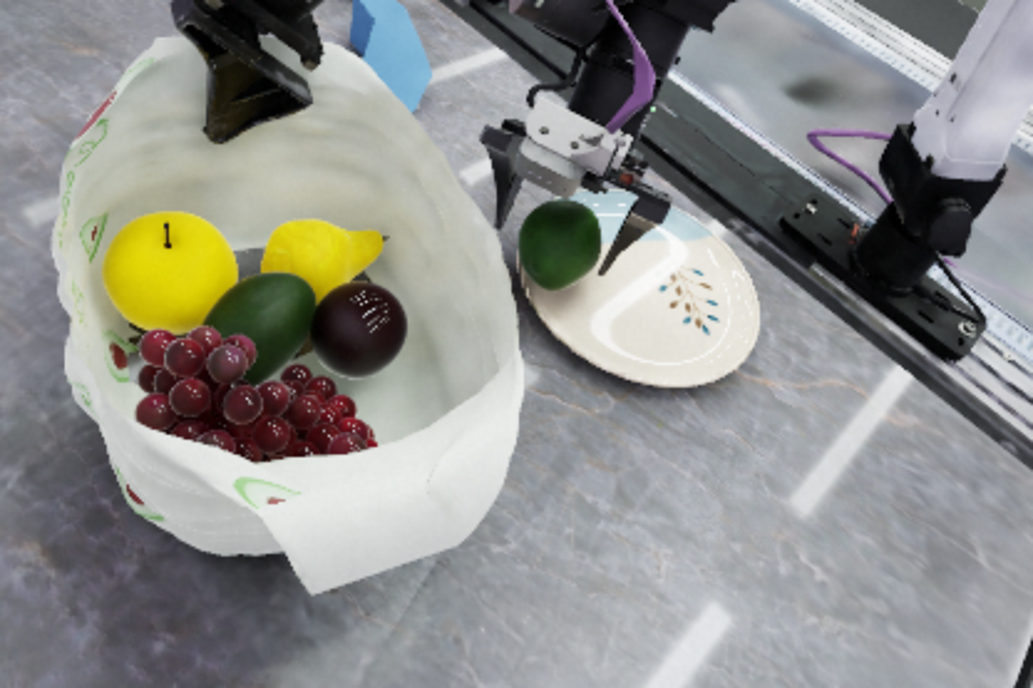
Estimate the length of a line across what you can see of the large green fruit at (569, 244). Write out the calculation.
True span ≈ 6.5 cm
Endpoints: (519, 244), (603, 244)
Span in pixels = 603 - 519 = 84 px
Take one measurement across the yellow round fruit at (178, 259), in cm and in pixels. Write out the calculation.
True span ≈ 7.5 cm
Endpoints: (123, 315), (212, 226)
Span in pixels = √((212 - 123)² + (315 - 226)²) = 126 px
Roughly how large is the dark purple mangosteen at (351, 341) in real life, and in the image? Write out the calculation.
True span ≈ 6.3 cm
Endpoints: (335, 374), (380, 286)
Span in pixels = √((380 - 335)² + (374 - 286)²) = 99 px
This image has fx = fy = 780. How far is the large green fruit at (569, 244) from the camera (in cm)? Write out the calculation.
Distance from the camera = focal length × true span / span in pixels = 780 × 6.5 / 84 = 60.4 cm
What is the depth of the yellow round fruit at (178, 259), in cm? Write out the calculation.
Distance from the camera = focal length × true span / span in pixels = 780 × 7.5 / 126 = 46.4 cm
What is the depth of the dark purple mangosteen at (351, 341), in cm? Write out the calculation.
Distance from the camera = focal length × true span / span in pixels = 780 × 6.3 / 99 = 49.6 cm
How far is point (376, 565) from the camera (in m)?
0.33
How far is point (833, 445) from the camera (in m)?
0.59
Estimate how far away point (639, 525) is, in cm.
51.0
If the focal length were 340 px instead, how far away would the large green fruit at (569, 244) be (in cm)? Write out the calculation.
Distance from the camera = focal length × true span / span in pixels = 340 × 6.5 / 84 = 26.3 cm
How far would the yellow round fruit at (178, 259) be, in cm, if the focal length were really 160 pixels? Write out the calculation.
Distance from the camera = focal length × true span / span in pixels = 160 × 7.5 / 126 = 9.5 cm
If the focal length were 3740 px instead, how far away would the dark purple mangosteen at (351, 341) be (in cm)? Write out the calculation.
Distance from the camera = focal length × true span / span in pixels = 3740 × 6.3 / 99 = 238.0 cm
